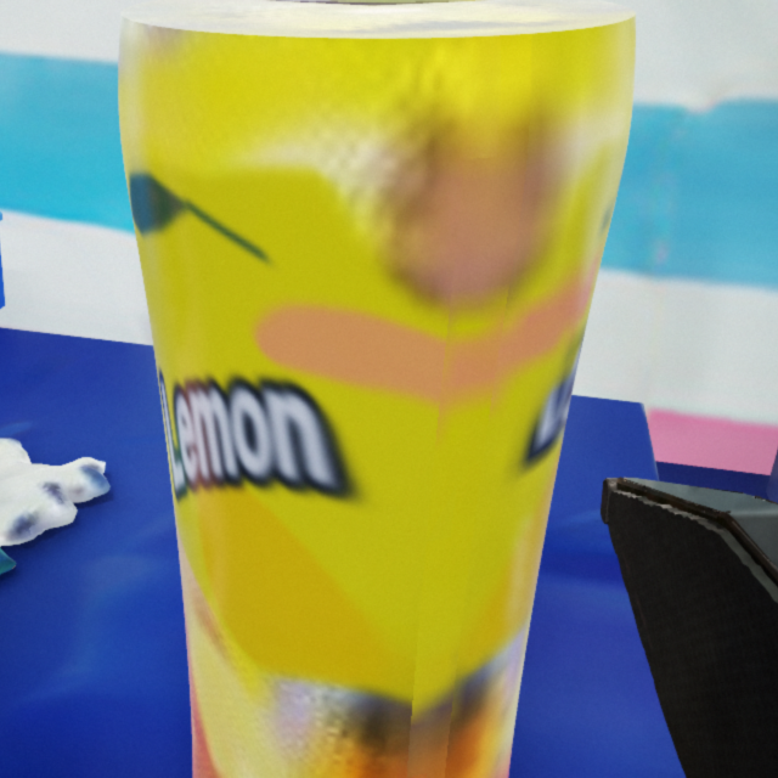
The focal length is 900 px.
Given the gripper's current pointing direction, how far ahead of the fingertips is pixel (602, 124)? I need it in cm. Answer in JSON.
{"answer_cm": 0.6}
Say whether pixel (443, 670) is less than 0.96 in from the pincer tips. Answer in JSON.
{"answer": false}
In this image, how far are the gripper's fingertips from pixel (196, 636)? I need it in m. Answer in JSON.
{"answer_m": 0.045}
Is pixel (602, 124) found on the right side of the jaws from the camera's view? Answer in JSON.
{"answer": true}
